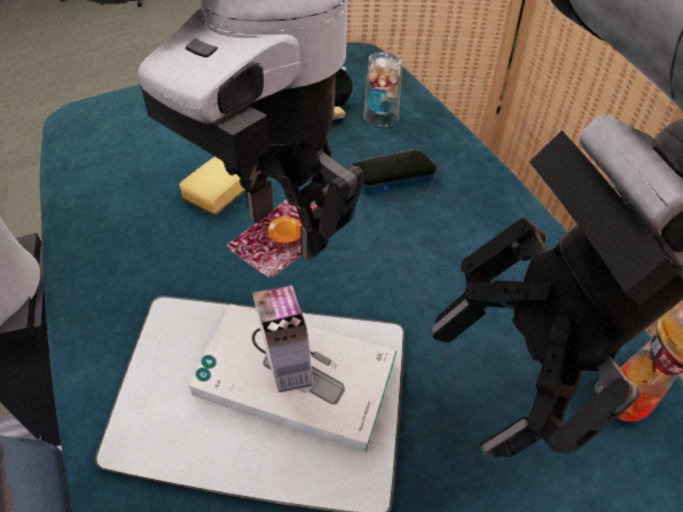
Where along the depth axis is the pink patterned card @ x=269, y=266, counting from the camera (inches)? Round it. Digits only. 17
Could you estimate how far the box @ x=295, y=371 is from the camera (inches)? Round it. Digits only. 19
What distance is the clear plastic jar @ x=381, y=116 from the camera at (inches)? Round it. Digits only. 34
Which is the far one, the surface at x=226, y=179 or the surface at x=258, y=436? surface at x=226, y=179
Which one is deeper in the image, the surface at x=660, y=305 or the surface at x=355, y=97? surface at x=355, y=97
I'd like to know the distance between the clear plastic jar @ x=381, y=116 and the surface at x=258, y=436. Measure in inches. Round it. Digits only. 22
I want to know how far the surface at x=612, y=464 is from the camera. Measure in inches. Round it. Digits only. 20
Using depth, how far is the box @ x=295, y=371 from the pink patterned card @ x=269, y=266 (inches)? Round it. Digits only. 5
